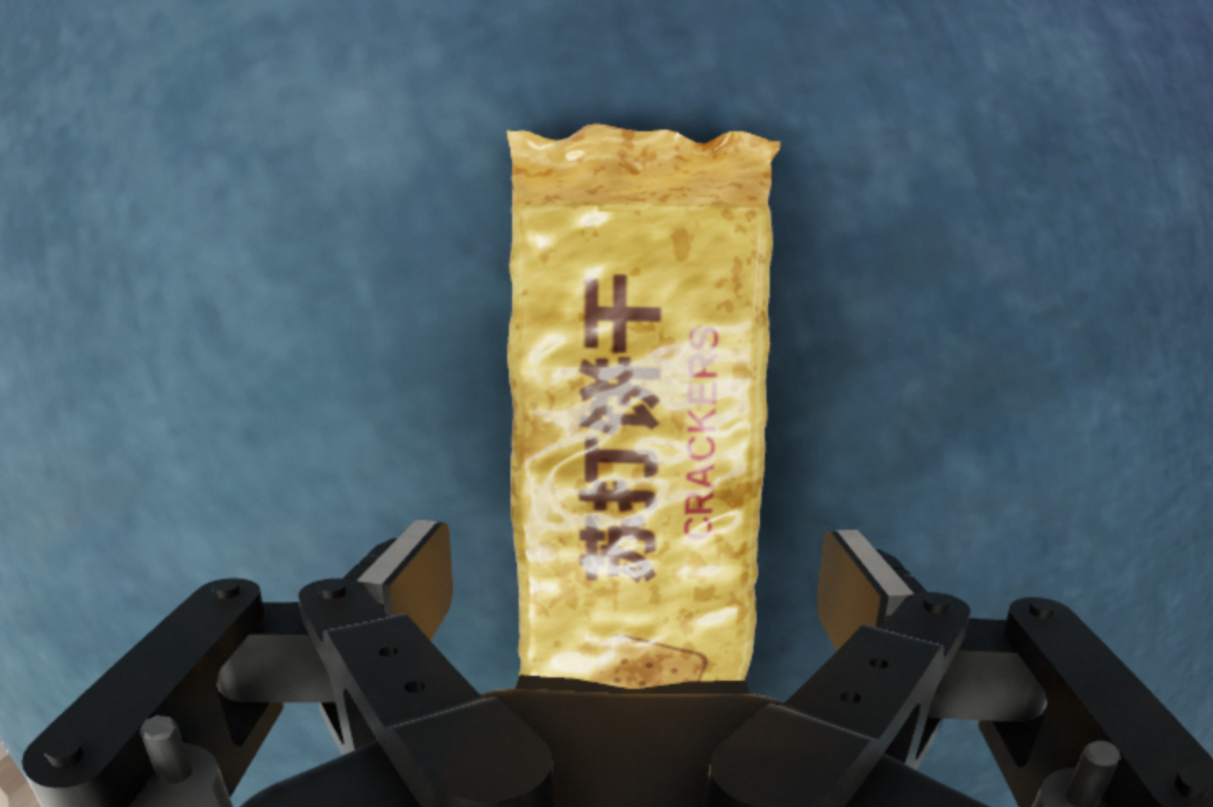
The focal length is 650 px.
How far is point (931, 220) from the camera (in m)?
0.16
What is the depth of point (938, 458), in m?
0.17
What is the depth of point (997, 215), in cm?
16.2
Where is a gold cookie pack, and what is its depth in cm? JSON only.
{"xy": [637, 261], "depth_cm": 13.2}
